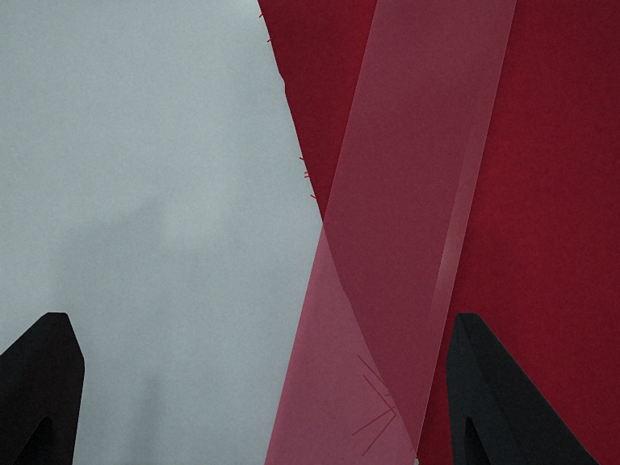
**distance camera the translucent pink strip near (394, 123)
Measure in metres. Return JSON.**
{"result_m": 0.175}

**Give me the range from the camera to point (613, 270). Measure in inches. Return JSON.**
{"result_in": 6.8}

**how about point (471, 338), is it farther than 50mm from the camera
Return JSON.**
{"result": true}

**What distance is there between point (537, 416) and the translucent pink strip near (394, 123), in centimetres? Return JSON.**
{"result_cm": 10.5}

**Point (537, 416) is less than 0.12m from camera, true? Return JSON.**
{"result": true}

